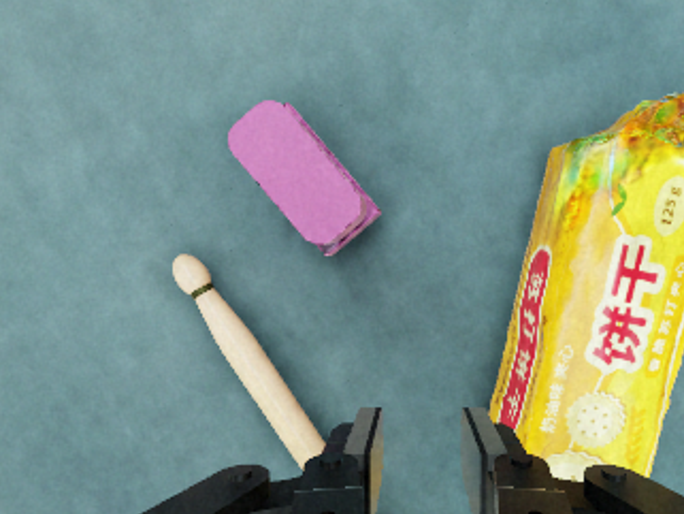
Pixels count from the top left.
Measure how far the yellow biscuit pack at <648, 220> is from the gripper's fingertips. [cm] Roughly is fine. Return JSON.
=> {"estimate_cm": 11}
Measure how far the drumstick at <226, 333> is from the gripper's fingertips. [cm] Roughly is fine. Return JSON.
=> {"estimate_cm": 12}
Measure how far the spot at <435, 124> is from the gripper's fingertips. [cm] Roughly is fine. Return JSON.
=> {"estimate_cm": 15}
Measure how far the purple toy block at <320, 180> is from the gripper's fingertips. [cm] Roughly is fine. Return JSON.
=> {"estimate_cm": 11}
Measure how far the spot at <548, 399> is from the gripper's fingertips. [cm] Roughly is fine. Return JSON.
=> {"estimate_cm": 6}
